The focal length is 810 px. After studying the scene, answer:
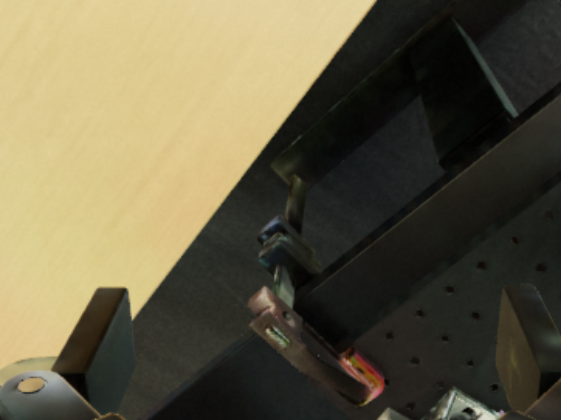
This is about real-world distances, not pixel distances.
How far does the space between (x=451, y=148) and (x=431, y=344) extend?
10.84 inches

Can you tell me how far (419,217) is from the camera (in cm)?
50.0

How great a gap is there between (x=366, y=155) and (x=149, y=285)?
0.771m

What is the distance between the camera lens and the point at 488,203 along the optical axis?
0.492 m

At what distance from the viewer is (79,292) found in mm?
582

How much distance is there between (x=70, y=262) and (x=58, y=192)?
5.2 centimetres

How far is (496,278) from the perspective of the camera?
1.632 ft

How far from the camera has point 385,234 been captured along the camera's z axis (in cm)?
50.6

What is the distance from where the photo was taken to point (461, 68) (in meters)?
0.916

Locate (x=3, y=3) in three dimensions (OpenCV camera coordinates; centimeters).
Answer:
(-16.7, -12.5, 50.4)

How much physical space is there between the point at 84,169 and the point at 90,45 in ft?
0.272

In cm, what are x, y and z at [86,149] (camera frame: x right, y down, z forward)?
(-12.6, -3.9, 53.8)

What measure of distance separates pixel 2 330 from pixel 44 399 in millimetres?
489

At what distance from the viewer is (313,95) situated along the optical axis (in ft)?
4.152

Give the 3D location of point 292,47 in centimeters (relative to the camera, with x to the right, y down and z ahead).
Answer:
(0.7, -9.9, 49.8)

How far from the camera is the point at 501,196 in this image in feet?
1.604

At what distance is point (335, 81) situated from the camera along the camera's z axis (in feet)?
4.113
